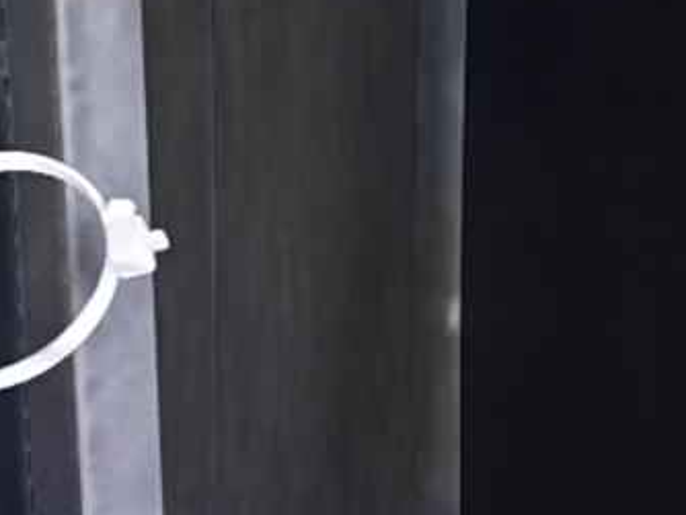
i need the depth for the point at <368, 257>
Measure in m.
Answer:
0.368
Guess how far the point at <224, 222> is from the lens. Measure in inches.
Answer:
13.5
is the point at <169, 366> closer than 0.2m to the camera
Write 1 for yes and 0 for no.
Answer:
0
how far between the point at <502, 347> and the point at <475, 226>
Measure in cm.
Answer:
3.3
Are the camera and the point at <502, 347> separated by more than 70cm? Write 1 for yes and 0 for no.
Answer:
0
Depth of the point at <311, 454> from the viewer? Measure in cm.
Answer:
36.6
